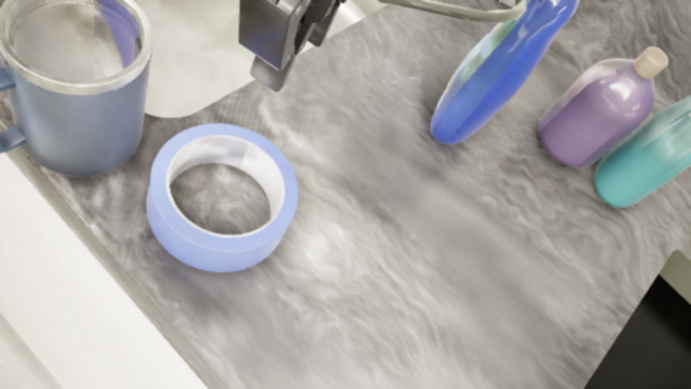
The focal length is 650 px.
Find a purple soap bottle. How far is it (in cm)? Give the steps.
Location: (632, 95)
Edge pixels: (553, 157), (661, 49)
Size in the image = √((661 − 553)² + (157 − 49)²) = 153 px
Physical size ≈ 13.4 cm
Distance from the camera = focal length × physical size ÷ size in the image = 650 × 13.4 ÷ 153 = 56.9 cm
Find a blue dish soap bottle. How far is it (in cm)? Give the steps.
Location: (492, 81)
Edge pixels: (476, 46), (524, 83)
Size in the image = √((524 − 476)² + (83 − 46)²) = 61 px
Physical size ≈ 5.1 cm
Distance from the camera = focal length × physical size ÷ size in the image = 650 × 5.1 ÷ 61 = 54.3 cm
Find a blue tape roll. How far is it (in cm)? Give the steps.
Location: (241, 255)
Edge pixels: (153, 164), (286, 230)
Size in the image = √((286 − 153)² + (230 − 164)²) = 148 px
Physical size ≈ 10.3 cm
Distance from the camera = focal length × physical size ÷ size in the image = 650 × 10.3 ÷ 148 = 45.2 cm
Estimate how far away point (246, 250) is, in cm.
44.3
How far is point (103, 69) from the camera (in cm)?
48.0
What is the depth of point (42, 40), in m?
0.439
